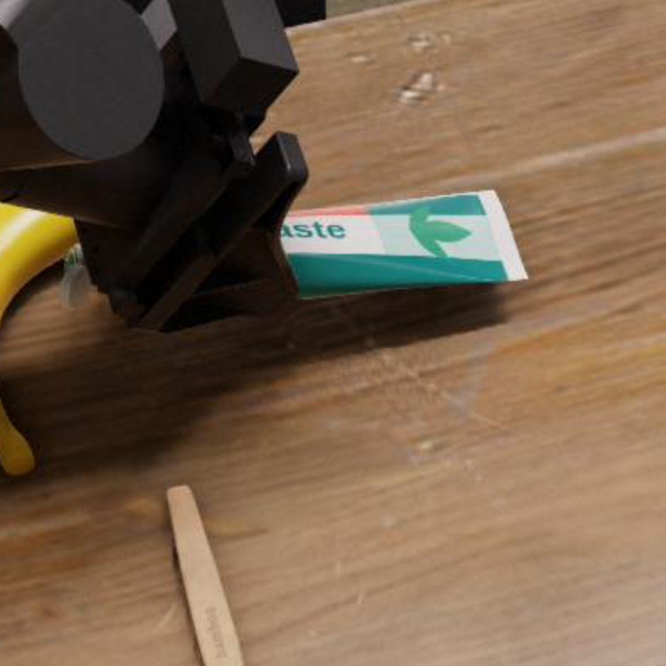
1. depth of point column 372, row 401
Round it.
About 107 centimetres.
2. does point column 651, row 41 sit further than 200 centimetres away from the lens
No.
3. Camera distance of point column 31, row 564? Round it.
About 102 centimetres.
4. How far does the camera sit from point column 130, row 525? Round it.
About 103 centimetres.
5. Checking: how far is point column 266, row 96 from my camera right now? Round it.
About 91 centimetres.
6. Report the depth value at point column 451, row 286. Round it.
About 110 centimetres.
